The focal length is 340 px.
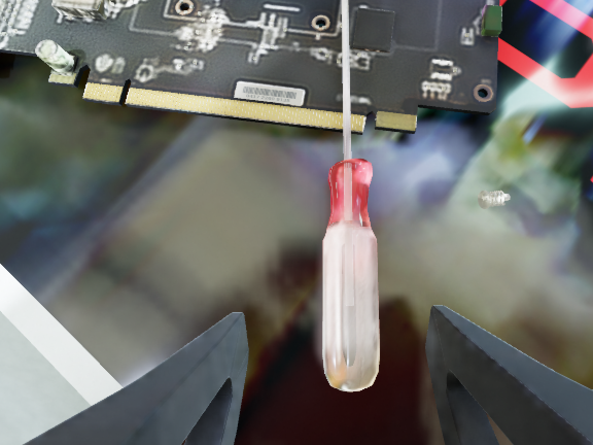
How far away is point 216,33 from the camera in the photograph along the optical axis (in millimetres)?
110

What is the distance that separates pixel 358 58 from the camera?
0.341 feet

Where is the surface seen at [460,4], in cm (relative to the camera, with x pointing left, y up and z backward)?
(-5.2, 6.9, -10.4)

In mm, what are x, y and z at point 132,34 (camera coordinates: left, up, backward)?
(51, 59, -113)

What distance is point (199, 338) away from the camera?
0.07 m

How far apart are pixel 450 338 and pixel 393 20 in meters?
0.10

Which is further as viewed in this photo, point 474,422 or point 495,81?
point 495,81

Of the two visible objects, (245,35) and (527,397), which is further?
(245,35)

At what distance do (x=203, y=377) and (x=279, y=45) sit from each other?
94 mm

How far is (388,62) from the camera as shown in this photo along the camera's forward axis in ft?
0.34

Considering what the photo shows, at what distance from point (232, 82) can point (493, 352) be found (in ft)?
0.32

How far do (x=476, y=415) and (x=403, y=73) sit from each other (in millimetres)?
91

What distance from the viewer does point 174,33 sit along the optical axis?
0.11 metres

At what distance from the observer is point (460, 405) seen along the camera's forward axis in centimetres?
6.6

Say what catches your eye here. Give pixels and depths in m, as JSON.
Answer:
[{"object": "screw", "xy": [497, 198], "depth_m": 0.091}, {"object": "clear handled screwdriver", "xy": [349, 262], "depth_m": 0.082}]

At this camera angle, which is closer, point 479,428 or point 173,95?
point 479,428

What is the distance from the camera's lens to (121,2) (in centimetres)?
11.6

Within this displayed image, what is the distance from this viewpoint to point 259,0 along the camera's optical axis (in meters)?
0.11
